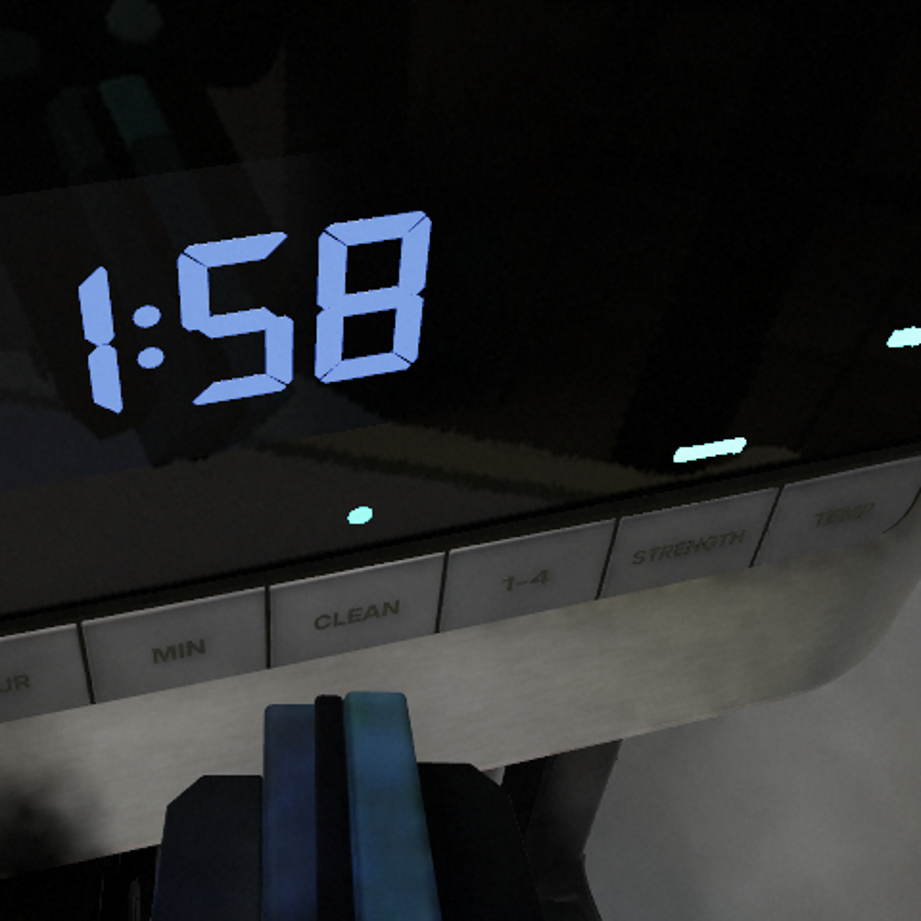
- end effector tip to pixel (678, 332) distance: 2 in
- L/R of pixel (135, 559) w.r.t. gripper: left
